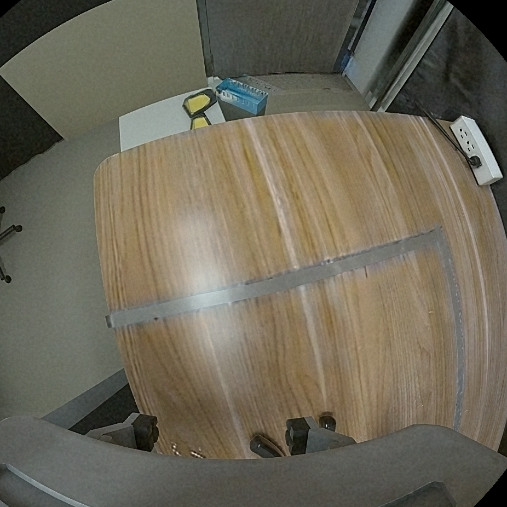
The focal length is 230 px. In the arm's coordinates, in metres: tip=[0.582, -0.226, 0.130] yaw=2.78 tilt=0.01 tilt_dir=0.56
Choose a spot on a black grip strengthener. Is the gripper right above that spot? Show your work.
Black grip strengthener: pixel (263, 449)
Spot straight below the gripper: (227, 369)
Offset right in the picture ≈ 0.038 m
Offset up in the picture ≈ -0.092 m
Picture right, in the arm's axes = (cos(yaw), sin(yaw)) = (cos(2.78), sin(2.78)) = (-0.935, 0.354)
Picture up, in the arm's axes = (-sin(yaw), cos(yaw)) = (-0.354, -0.935)
Move = offset right × picture right + offset up × picture up = 0.038 × (-0.935, 0.354) + (-0.092) × (-0.354, -0.935) = (-0.003, 0.099) m
Goal = tip + move = (0.582, -0.226) + (-0.003, 0.099) = (0.579, -0.127) m
Length of the move = √((-0.003)² + 0.099²) = 0.099 m
Lined up (within 0.02 m)? 0.099 ≥ 0.02, so no
